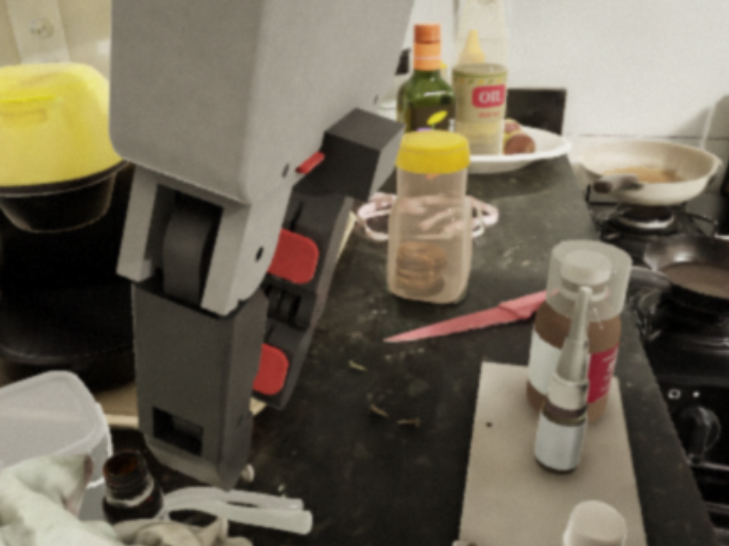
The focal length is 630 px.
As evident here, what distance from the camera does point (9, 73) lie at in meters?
0.412

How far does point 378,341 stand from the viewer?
55.1cm

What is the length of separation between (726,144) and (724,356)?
56.5 cm

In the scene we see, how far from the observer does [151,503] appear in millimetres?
334

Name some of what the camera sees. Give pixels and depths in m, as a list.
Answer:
- black frying pan [685,256]: 0.748 m
- small brown bottle [120,469]: 0.338 m
- white bottle cap [596,526]: 0.249 m

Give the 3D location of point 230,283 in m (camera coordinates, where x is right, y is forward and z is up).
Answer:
(-0.044, 0.206, -0.004)

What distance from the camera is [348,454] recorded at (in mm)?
429

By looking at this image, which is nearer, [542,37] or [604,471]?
[604,471]

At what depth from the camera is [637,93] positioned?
1.066 meters

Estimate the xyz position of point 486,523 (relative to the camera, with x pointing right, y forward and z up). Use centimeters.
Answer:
(6.9, 35.4, -14.0)

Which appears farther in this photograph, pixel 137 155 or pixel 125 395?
pixel 125 395

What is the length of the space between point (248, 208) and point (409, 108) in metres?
0.625

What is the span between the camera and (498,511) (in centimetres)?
36.1

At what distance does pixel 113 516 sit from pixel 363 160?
230 mm

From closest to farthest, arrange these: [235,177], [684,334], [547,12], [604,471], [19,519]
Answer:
[235,177]
[19,519]
[604,471]
[684,334]
[547,12]

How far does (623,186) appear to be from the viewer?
0.889m

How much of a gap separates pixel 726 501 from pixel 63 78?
2.422 feet

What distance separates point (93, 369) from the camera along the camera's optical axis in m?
0.475
